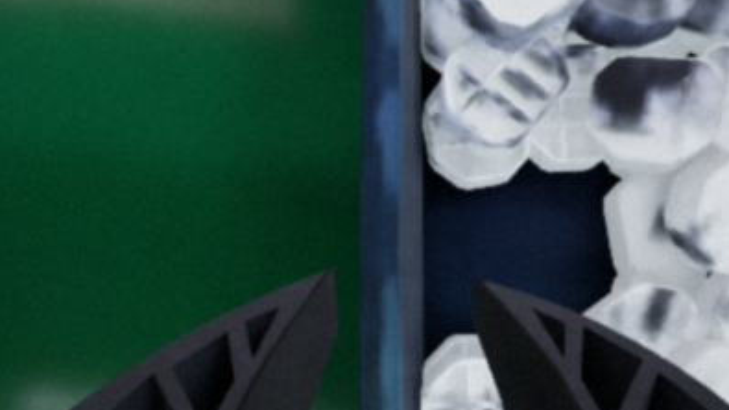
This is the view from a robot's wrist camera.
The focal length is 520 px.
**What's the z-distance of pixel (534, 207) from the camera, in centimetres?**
It's about 21.3 cm away.

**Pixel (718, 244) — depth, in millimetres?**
Looks like 168 mm.

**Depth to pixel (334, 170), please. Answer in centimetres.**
That's 23.4 cm.

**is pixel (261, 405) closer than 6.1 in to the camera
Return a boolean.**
true

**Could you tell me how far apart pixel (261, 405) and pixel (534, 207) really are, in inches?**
~6.7 in

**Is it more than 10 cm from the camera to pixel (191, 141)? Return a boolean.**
true

